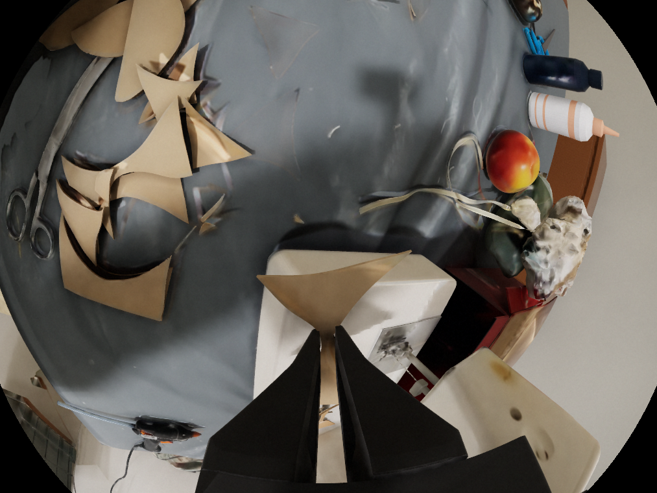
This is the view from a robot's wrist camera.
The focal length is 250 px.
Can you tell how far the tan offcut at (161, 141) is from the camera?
Roughly 11.6cm.
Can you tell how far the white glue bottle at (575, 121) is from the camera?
Roughly 17.2cm.
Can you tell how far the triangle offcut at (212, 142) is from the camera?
Roughly 13.9cm.
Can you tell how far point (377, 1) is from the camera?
Roughly 12.3cm.
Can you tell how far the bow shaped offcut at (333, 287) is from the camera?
Roughly 9.3cm.
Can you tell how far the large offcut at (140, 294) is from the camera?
Roughly 15.1cm.
